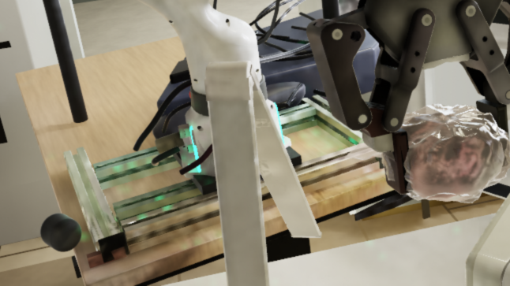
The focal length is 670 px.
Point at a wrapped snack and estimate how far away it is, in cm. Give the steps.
Location: (436, 171)
Opposite edges: (407, 153), (509, 153)
Size in the image = 509 - 407 = 102 px
True size ≈ 5.6 cm
Depth = focal length × true size / size in the image = 670 × 5.6 / 102 = 36.8 cm
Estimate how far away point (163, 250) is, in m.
0.98
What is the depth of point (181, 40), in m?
1.01
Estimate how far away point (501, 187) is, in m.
0.97
